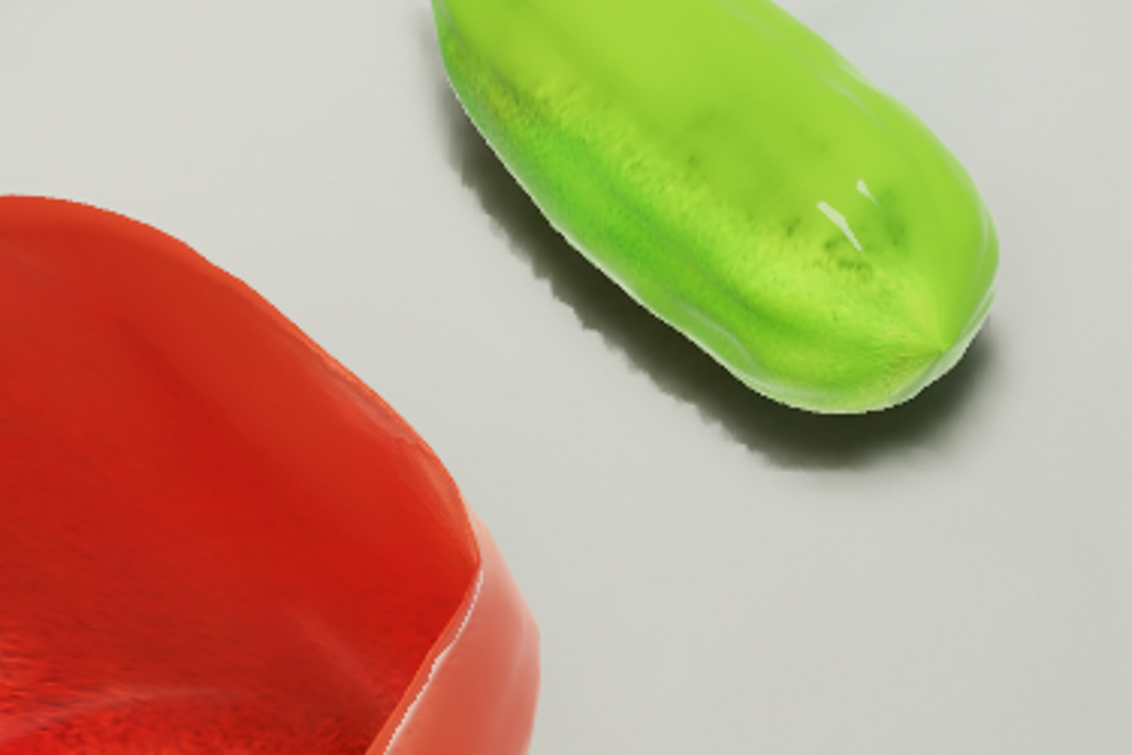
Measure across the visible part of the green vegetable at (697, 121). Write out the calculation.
Actual size ≈ 5.0 cm
Endpoints: (589, 259), (787, 9)
Size in pixels = √((787 - 589)² + (259 - 9)²) = 319 px
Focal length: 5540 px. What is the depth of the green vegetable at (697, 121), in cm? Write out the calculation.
Distance from the camera = focal length × actual size / size in pixels = 5540 × 5.0 / 319 = 86.8 cm
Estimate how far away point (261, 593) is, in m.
0.828
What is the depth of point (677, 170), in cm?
84.6
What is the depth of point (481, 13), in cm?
88.5
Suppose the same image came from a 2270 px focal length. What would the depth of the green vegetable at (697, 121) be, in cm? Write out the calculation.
Distance from the camera = focal length × actual size / size in pixels = 2270 × 5.0 / 319 = 35.6 cm
